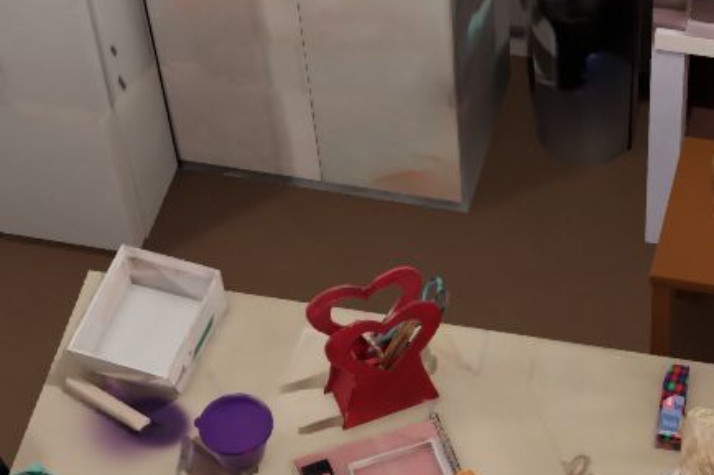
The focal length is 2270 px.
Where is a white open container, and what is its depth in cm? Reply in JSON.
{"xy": [140, 291], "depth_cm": 365.8}
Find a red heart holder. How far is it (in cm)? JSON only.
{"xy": [351, 349], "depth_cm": 346.7}
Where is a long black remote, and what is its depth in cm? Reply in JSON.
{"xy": [318, 474], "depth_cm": 341.0}
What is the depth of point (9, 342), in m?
4.587
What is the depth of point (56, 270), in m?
4.701
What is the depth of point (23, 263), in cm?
471.3
